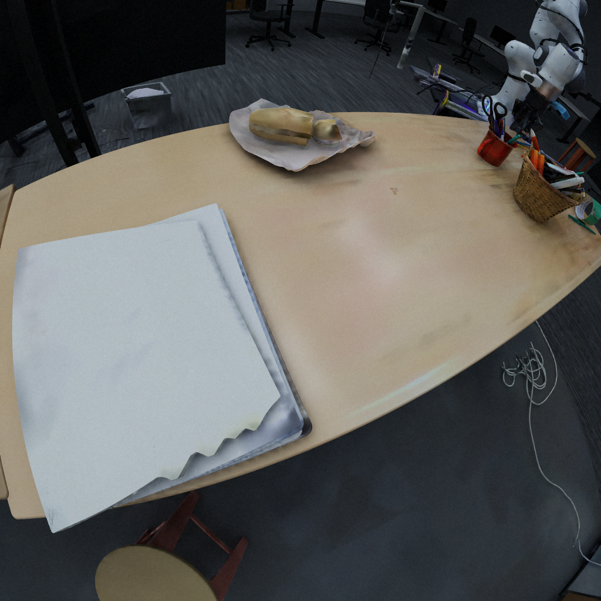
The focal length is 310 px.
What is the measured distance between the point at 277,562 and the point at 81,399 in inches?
49.23

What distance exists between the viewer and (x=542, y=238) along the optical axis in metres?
0.540

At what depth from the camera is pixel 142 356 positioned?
274mm

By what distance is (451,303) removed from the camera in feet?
1.369

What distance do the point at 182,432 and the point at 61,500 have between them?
0.492 feet

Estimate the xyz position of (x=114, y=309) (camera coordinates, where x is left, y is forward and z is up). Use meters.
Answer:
(0.200, 0.288, -0.009)

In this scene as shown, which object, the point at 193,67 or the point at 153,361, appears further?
the point at 193,67

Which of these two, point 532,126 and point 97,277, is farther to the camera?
point 532,126

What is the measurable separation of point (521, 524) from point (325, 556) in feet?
3.804

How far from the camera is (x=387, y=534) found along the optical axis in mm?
1059

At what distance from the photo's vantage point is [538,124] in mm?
589

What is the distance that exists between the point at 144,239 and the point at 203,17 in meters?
1.099

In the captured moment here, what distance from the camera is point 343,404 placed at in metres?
0.333

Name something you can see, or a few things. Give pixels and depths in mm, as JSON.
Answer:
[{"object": "red mug", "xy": [501, 149], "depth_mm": 584}, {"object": "brown wicker basket", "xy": [541, 202], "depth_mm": 507}]

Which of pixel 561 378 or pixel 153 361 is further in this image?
pixel 561 378

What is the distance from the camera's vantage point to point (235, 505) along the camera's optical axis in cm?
105.9

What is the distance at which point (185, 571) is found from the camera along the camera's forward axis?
485 mm

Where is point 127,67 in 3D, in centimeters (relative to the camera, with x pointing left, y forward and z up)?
(66.4, 80.3, 89.3)
